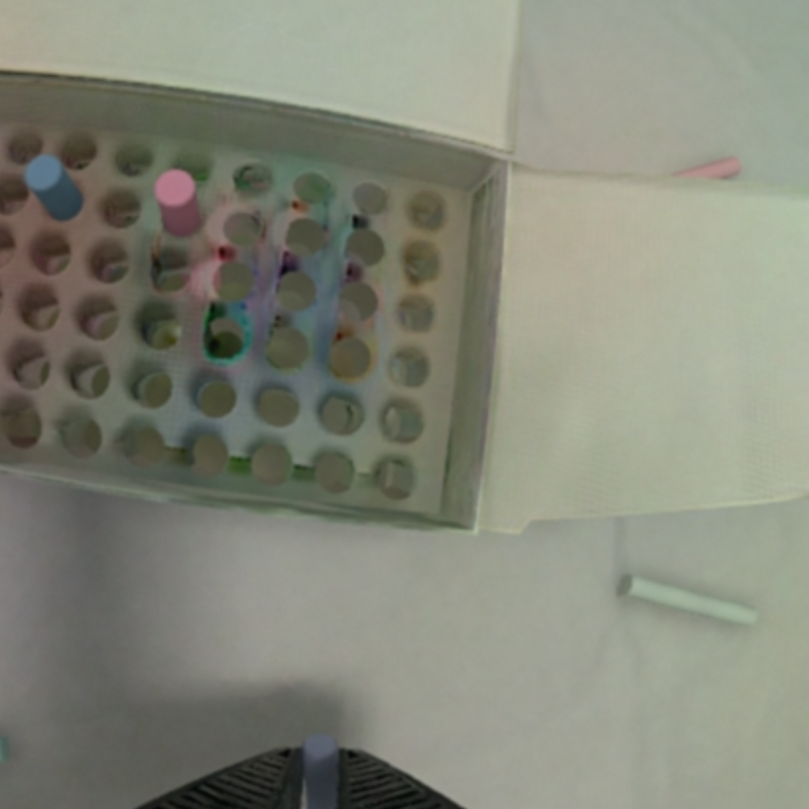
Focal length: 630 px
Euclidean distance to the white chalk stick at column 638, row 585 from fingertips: 127 mm
